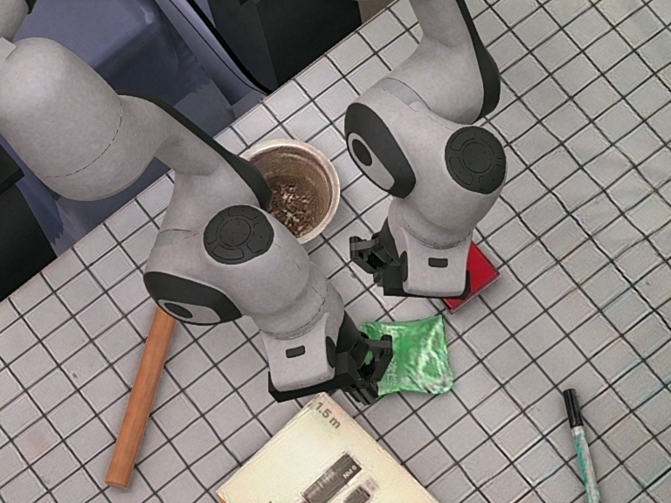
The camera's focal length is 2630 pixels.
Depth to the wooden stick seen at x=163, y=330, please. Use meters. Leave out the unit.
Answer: 3.00
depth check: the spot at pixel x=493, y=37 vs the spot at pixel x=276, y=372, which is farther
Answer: spot at pixel x=493, y=37
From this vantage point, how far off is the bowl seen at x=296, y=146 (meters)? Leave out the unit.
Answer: 3.03
